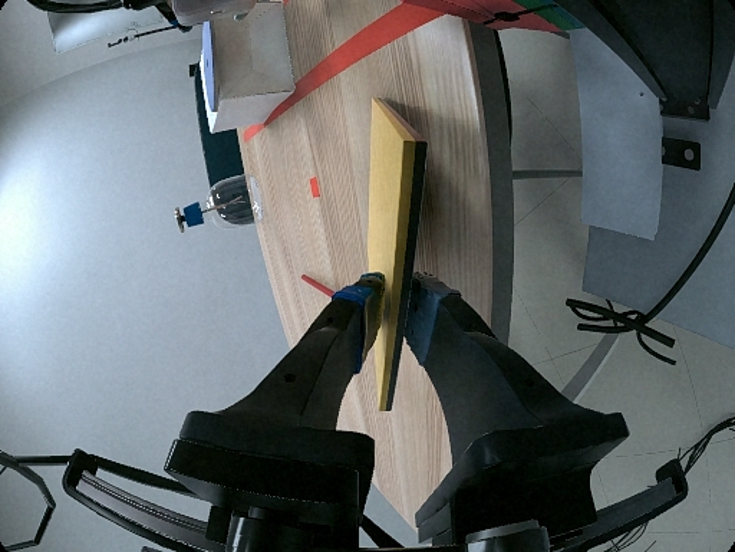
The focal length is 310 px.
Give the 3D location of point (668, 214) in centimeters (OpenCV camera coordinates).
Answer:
(28.5, -5.8, 19.4)

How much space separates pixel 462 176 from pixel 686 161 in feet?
0.75

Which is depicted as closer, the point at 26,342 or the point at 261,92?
the point at 261,92

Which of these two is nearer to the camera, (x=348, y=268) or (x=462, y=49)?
(x=462, y=49)

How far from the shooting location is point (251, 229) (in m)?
1.25

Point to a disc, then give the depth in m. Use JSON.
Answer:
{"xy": [213, 42], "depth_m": 0.194}

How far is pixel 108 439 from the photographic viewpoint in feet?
2.39

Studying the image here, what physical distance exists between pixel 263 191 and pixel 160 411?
0.89m

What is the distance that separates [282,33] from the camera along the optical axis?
0.808 feet

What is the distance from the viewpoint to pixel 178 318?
100.9cm

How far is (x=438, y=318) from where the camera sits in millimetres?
89

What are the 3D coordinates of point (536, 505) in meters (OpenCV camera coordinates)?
(0.031, 0.042, 0.041)

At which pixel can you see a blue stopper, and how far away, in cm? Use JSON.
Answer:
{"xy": [188, 216], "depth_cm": 46.9}

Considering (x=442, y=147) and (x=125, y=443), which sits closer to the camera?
(x=442, y=147)

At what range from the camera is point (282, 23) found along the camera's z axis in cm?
24.2

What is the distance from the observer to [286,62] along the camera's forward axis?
258 mm

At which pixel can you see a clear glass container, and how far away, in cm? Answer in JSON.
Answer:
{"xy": [239, 212], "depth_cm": 49.1}

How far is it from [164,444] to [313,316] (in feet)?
2.88

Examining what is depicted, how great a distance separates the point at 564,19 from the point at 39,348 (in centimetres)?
159.5

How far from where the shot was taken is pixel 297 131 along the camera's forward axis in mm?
301

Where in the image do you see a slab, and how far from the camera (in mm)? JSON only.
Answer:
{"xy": [408, 155], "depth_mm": 66}
